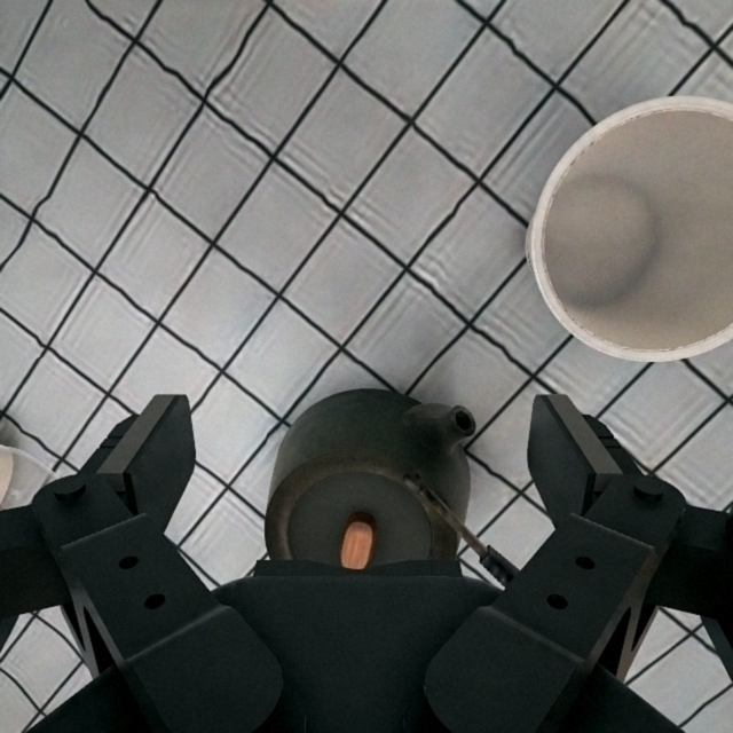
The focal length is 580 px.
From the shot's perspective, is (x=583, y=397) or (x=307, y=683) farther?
(x=583, y=397)

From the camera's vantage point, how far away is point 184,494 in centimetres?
30.4

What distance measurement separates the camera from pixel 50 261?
0.919 feet

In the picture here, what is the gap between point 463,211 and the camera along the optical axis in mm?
255

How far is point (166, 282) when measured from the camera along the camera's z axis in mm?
276

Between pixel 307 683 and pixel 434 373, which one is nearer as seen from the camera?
pixel 307 683

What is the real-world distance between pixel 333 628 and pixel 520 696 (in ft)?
0.088

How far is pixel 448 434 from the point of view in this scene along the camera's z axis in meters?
0.229

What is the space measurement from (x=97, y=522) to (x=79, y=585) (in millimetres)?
18

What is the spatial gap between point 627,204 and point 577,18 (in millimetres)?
75

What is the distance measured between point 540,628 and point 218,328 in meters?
0.235

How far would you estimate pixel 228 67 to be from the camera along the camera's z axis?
0.250 m

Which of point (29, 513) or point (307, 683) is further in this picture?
point (29, 513)

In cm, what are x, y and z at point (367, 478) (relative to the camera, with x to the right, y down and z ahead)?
(0.0, 4.5, 23.3)

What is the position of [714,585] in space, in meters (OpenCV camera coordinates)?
(0.058, 0.037, 0.098)

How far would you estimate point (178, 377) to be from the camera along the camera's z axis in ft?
0.945

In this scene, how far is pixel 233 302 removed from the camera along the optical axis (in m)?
0.276
